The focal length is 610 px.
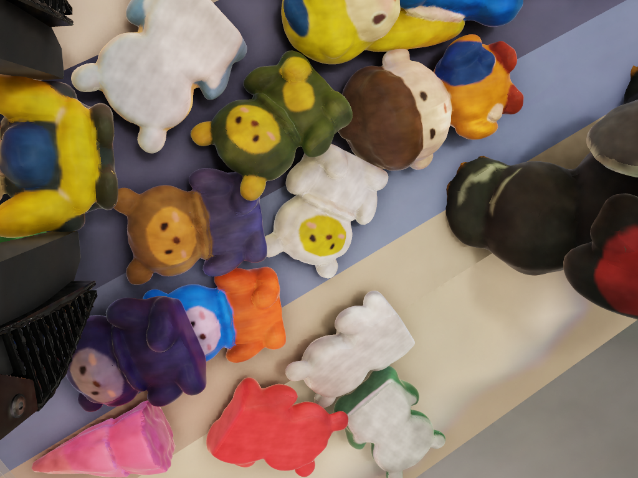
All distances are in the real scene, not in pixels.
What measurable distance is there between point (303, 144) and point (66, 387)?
13.2 centimetres

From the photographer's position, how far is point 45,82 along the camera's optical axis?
177 millimetres

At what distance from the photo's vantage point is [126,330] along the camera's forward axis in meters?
0.220

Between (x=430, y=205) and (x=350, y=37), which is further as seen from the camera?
(x=430, y=205)

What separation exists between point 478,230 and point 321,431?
114 mm

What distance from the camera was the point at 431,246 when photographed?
0.946ft

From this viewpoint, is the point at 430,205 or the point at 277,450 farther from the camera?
the point at 430,205

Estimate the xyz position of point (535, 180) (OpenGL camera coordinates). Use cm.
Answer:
(9.3, 2.5, -26.2)

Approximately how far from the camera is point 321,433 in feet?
0.871

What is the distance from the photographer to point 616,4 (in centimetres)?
29.6

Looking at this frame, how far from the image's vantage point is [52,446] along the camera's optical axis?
24.3 centimetres

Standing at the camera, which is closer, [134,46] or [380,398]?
[134,46]

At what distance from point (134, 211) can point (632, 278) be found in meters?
0.177

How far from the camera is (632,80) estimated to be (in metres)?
0.308

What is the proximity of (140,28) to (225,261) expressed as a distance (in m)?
0.089

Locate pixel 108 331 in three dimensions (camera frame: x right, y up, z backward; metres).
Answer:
(-0.077, -0.034, -0.223)

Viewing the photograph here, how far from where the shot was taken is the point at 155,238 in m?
0.222
